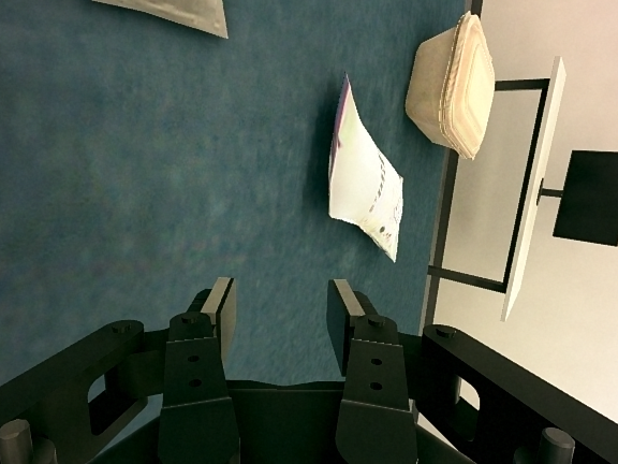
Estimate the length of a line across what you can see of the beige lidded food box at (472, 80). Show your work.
Physical span ≈ 14.0 cm
Opposite edges: (459, 147), (482, 30)
Apparent span = sqrt((482 - 459)^2 + (147 - 30)^2) = 119 px
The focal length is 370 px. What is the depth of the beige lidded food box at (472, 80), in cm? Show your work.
Distance from the camera = focal length * physical span / apparent span = 370 * 14.0 / 119 = 43.5 cm
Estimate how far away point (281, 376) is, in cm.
35.0
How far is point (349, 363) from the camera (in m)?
0.081
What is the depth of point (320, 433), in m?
0.069
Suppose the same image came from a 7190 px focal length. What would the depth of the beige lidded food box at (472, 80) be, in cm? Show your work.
Distance from the camera = focal length * physical span / apparent span = 7190 * 14.0 / 119 = 845.9 cm
